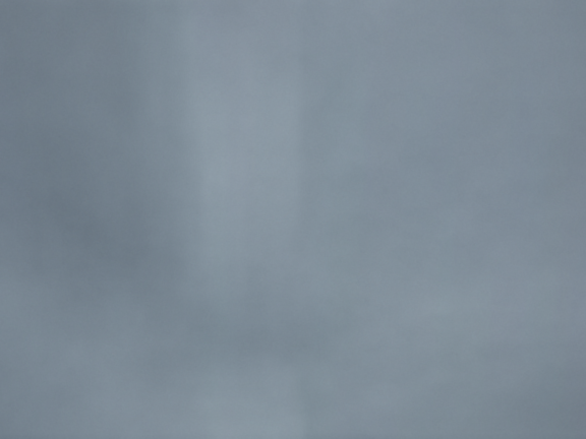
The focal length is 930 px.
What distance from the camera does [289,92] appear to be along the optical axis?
10.0 centimetres

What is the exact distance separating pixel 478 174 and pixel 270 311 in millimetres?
28

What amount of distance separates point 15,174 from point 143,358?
0.087ft

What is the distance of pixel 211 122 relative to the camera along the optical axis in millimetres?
101

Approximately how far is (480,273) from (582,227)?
0.01 metres

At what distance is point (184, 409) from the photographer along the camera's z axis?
11.3 cm

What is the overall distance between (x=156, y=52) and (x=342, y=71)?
0.065 feet

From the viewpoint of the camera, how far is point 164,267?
10.7cm

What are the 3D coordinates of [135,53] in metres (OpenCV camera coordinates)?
(-0.017, -0.018, 0.098)

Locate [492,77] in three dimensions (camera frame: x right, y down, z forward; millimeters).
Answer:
(21, -15, 100)

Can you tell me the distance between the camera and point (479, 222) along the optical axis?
0.346 ft

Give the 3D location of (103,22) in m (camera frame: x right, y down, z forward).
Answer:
(-0.020, -0.021, 0.097)

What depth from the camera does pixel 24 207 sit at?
4.08 inches

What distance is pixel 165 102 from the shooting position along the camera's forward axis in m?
0.10

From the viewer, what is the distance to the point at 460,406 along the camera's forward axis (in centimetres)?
11.4

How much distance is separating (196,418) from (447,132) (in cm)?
4.6

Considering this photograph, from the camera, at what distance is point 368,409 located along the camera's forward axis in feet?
0.37

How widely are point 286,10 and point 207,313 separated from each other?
0.119 ft
